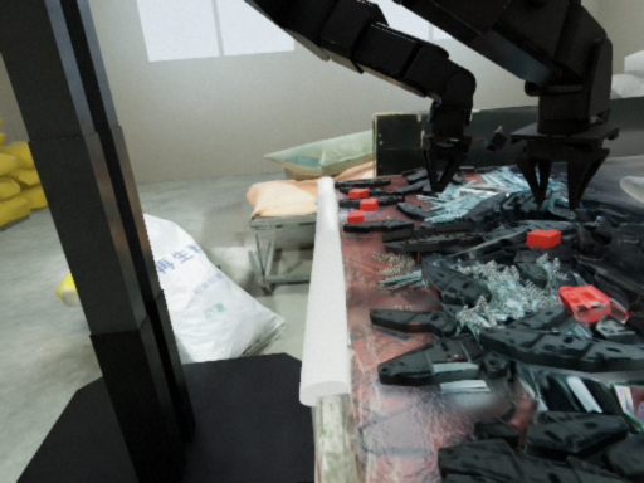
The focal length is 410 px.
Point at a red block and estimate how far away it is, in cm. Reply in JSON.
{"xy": [551, 234], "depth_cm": 55.7}
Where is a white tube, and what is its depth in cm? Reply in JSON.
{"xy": [326, 281], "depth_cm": 52.8}
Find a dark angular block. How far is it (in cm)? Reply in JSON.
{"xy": [494, 425], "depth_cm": 30.3}
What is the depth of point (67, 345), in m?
1.724
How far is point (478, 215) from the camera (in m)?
0.657
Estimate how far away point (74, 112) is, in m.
0.551
